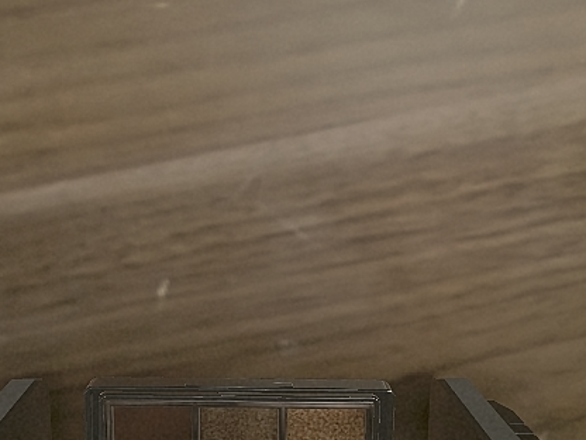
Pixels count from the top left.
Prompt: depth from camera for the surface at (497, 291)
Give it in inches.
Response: Depth: 5.9 inches.

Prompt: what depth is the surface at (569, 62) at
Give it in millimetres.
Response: Depth: 143 millimetres.

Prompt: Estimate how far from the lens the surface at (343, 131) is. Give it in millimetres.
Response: I'd estimate 141 millimetres.

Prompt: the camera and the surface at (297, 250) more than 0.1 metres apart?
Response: yes

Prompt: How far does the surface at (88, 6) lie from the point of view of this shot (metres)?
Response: 0.134 metres.

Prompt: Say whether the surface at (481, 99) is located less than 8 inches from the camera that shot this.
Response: yes

